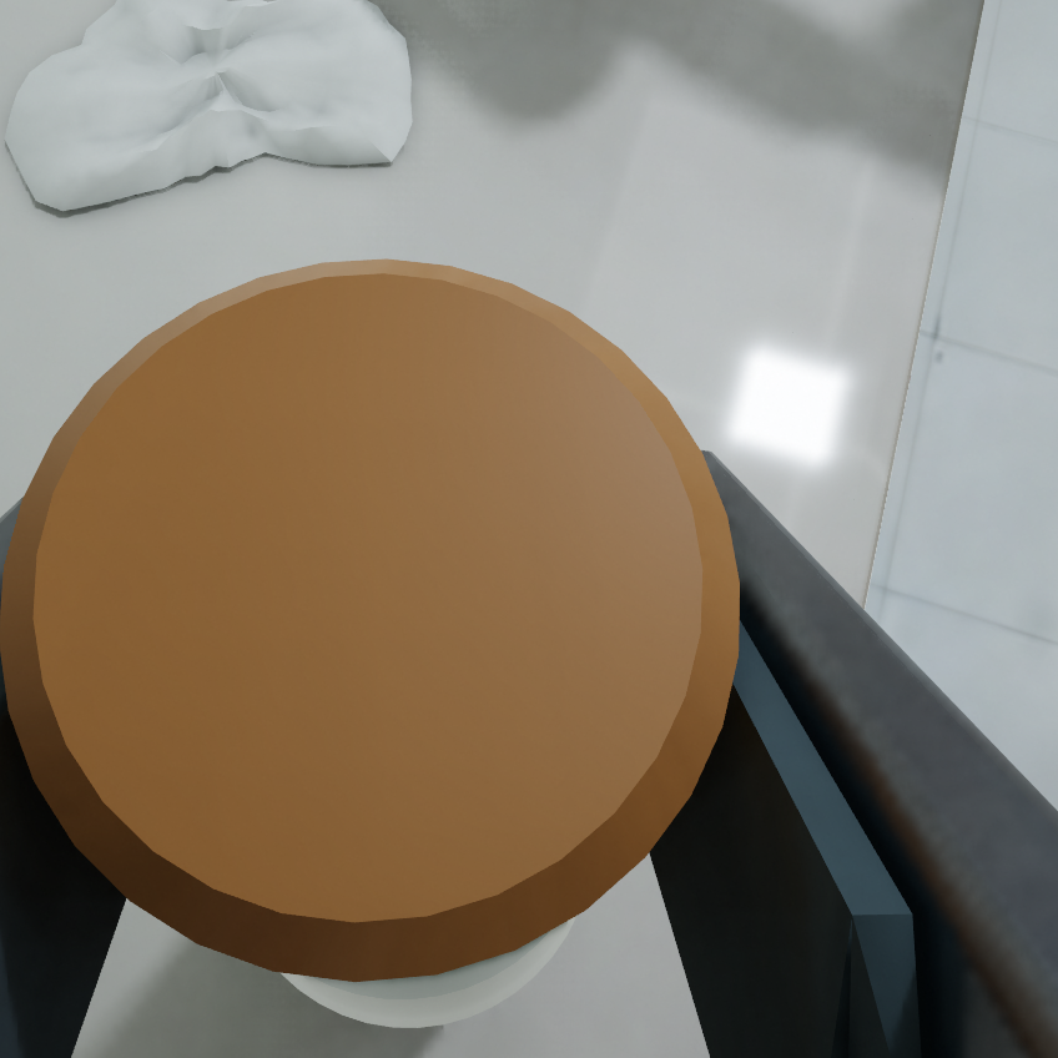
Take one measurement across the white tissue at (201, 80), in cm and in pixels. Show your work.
Actual size ≈ 13.8 cm
Edge pixels: (11, 109), (406, 49)
Size in pixels = √((406 - 11)² + (109 - 49)²) = 400 px
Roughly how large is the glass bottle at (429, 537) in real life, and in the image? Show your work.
Actual size ≈ 2.9 cm
Edge pixels: (152, 915), (586, 324)
Size in pixels = √((586 - 152)² + (915 - 324)²) = 733 px
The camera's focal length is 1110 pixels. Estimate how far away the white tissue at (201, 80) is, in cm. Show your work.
Distance from the camera = focal length · actual size / size in pixels = 1110 · 13.8 / 400 = 38.3 cm
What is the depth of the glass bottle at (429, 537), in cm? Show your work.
Distance from the camera = focal length · actual size / size in pixels = 1110 · 2.9 / 733 = 4.4 cm
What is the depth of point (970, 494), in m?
1.148
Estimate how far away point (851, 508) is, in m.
0.338
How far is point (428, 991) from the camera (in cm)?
10.6
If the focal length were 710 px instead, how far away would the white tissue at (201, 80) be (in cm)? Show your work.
Distance from the camera = focal length · actual size / size in pixels = 710 · 13.8 / 400 = 24.5 cm
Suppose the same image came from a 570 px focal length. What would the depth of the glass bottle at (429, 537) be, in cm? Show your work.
Distance from the camera = focal length · actual size / size in pixels = 570 · 2.9 / 733 = 2.3 cm
